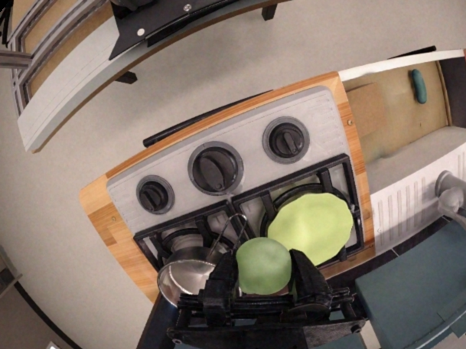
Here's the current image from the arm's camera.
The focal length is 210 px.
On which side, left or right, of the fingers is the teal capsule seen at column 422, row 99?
right
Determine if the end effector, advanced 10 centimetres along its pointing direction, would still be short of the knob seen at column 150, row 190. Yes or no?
no
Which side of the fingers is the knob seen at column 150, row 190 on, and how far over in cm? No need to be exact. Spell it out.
eleven centimetres to the left
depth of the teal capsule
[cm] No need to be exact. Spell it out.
twenty-six centimetres
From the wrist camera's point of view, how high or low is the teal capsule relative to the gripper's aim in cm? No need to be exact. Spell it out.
seventeen centimetres up
